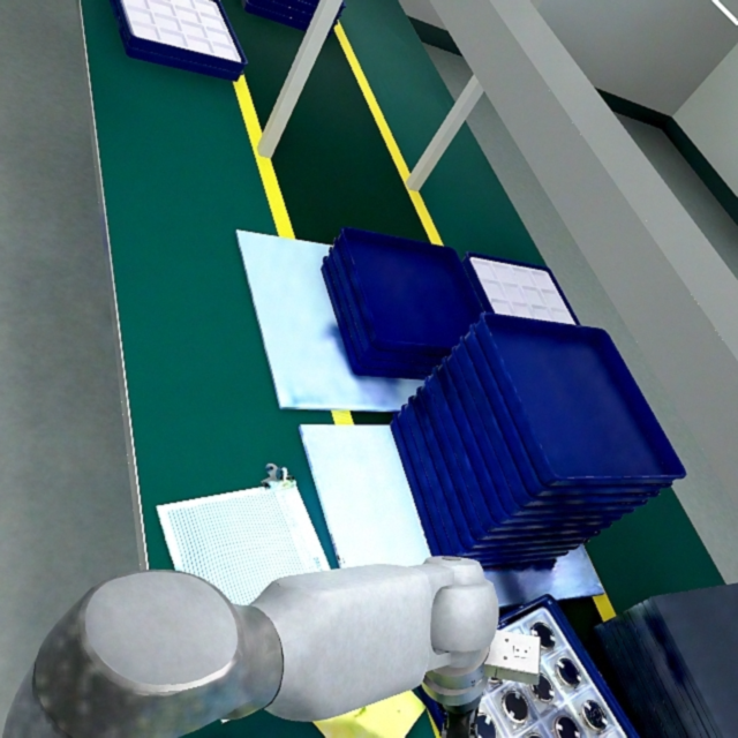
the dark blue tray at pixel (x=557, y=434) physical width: 0.421 m
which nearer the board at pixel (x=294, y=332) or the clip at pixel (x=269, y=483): The clip
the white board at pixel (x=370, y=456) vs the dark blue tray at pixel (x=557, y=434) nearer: The dark blue tray
